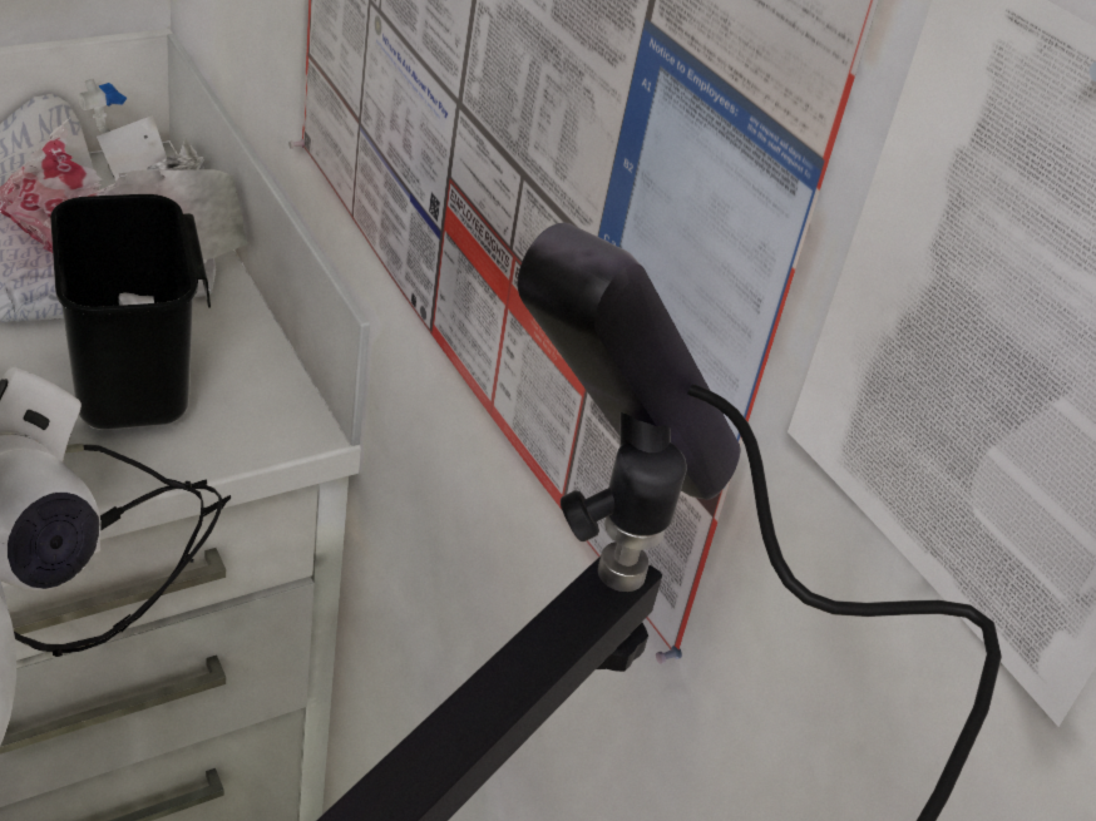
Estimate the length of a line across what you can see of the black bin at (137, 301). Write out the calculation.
Physical size ≈ 23.7 cm
Edge pixels: (124, 194), (144, 427)
Apparent size = √((144 - 124)² + (427 - 194)²) = 234 px
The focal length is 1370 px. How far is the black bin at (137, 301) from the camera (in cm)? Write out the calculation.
Depth = focal length × physical size / apparent size = 1370 × 23.7 / 234 = 138.8 cm
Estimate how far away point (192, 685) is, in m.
1.439
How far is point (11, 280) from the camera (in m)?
1.447
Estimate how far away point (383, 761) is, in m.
0.437
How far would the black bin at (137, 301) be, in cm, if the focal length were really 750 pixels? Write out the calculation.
Depth = focal length × physical size / apparent size = 750 × 23.7 / 234 = 76.0 cm
